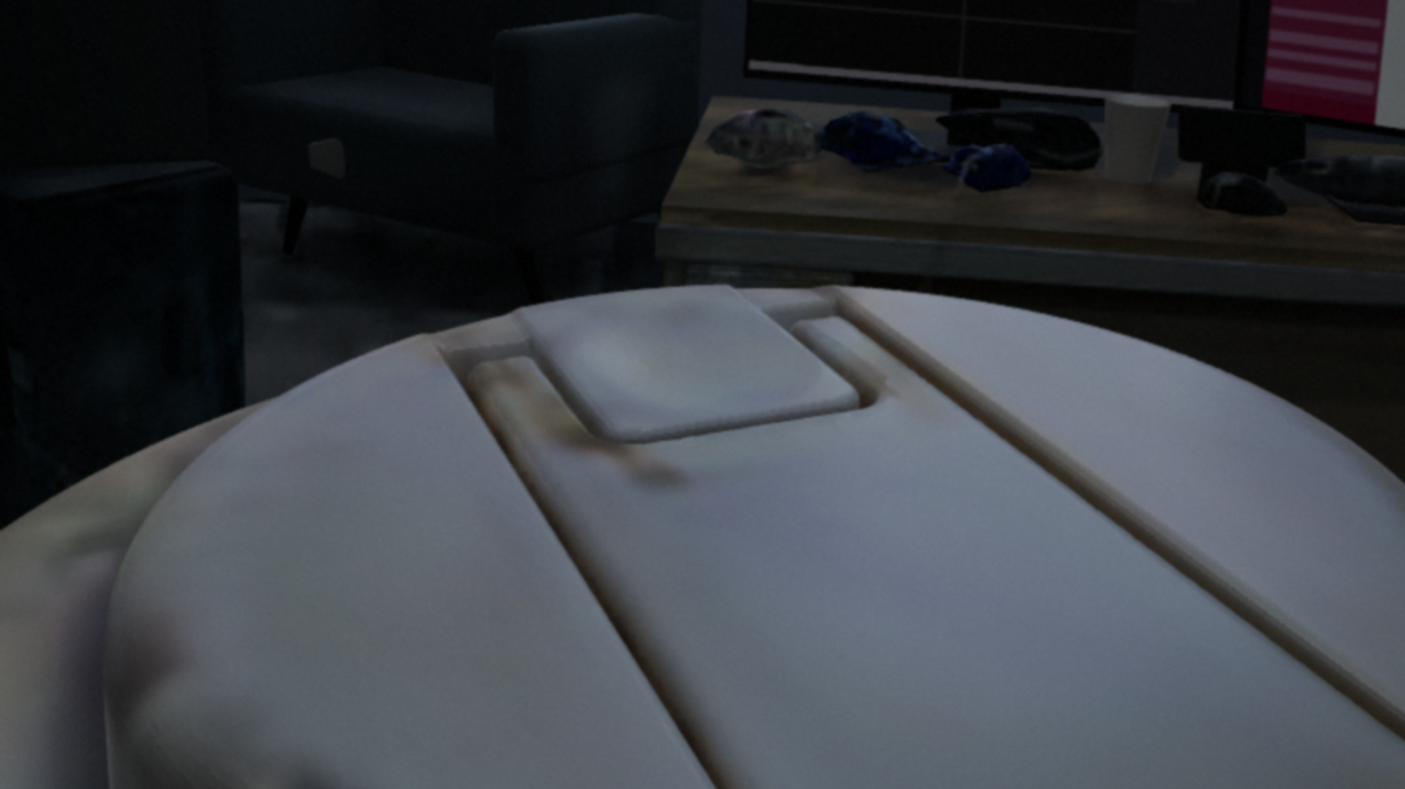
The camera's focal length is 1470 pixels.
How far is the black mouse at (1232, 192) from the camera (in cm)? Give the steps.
Actual size ≈ 8.0 cm
Opposite edges: (1204, 188), (1283, 201)
Size in the image = √((1283 − 1204)² + (201 − 188)²) = 80 px
Depth = focal length × actual size ÷ size in the image = 1470 × 8.0 ÷ 80 = 147.0 cm
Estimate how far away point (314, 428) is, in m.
0.065
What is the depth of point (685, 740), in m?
0.048
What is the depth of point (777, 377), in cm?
7.4
